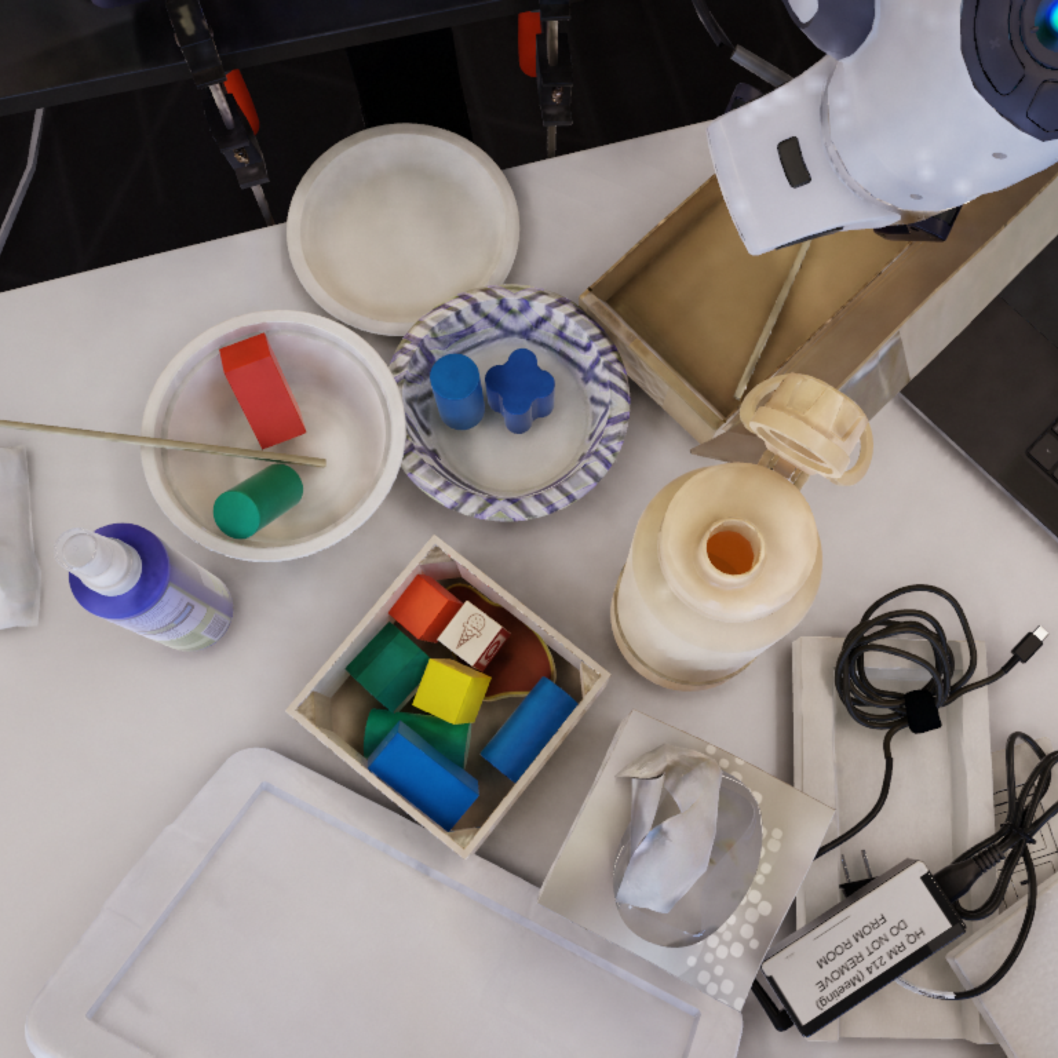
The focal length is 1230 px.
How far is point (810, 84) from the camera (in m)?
0.533
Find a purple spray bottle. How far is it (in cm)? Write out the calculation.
Position in the image: (196, 609)
Edge pixels: (130, 629), (178, 551)
Size in the image = √((178 - 130)² + (629 - 551)²) = 92 px
Real size ≈ 4.8 cm
Distance from the camera = focal length × real size / size in the image = 1230 × 4.8 / 92 = 64.2 cm
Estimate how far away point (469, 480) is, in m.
0.775
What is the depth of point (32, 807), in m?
0.729
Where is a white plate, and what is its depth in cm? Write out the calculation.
Position in the image: (372, 215)
Edge pixels: (297, 277), (501, 170)
Size in the image = √((501 - 297)² + (277 - 170)²) = 230 px
Real size ≈ 15.1 cm
Distance from the camera = focal length × real size / size in the image = 1230 × 15.1 / 230 = 80.8 cm
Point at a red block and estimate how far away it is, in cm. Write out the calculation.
Position in the image: (263, 400)
Edge pixels: (239, 341), (284, 440)
Size in the image = √((284 - 239)² + (440 - 341)²) = 109 px
Real size ≈ 6.5 cm
Distance from the camera = focal length × real size / size in the image = 1230 × 6.5 / 109 = 73.3 cm
